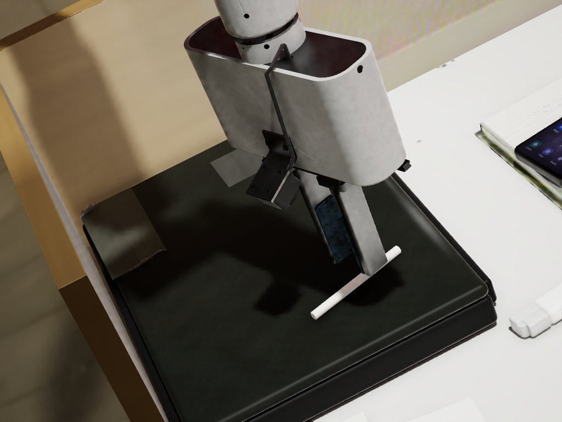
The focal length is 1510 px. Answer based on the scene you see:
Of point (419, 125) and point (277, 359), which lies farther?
point (419, 125)

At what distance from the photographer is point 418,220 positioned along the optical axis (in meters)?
1.185

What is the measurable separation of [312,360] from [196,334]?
11.4 centimetres

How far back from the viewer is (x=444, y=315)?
1096 mm

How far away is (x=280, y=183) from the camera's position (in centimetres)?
102.6

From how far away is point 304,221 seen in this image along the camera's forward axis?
1.237 meters

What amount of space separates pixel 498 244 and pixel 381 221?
9.4cm

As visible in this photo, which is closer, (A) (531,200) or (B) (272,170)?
(B) (272,170)

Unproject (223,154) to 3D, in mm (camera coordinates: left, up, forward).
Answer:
(52, 51, 1365)

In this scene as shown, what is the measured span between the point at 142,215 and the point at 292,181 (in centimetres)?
32.1

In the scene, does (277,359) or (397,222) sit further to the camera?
(397,222)

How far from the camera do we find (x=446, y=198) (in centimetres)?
126.8

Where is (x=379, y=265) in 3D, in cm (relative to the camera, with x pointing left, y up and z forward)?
(-7.2, -3.9, 109.7)

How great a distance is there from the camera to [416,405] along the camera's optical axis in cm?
108.1

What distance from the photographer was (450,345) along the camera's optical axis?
1120 millimetres

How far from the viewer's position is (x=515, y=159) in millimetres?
1271

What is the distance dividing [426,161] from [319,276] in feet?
0.662
